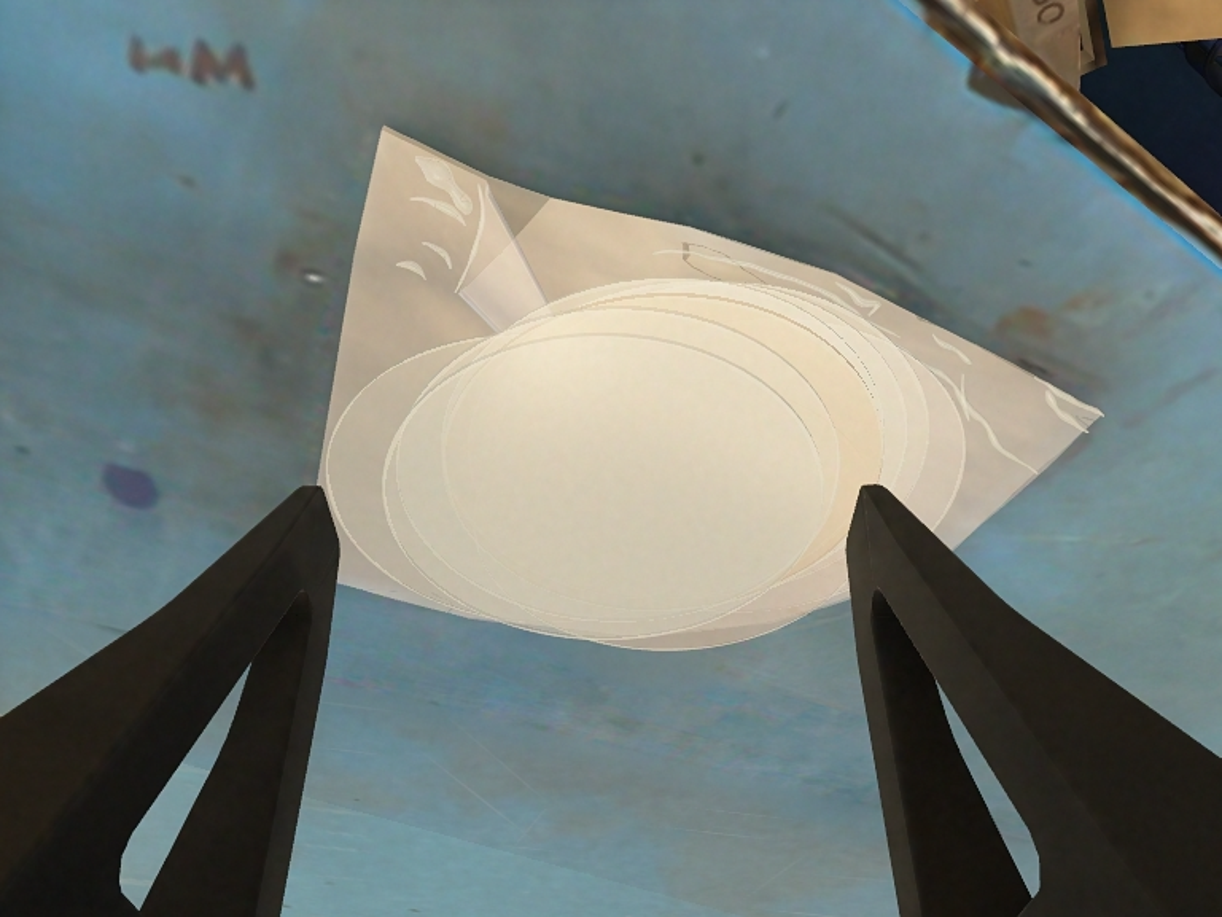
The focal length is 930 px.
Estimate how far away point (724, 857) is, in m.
0.264
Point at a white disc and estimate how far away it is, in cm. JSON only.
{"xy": [669, 462], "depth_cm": 13.6}
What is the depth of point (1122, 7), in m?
0.253
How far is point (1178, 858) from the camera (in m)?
0.069
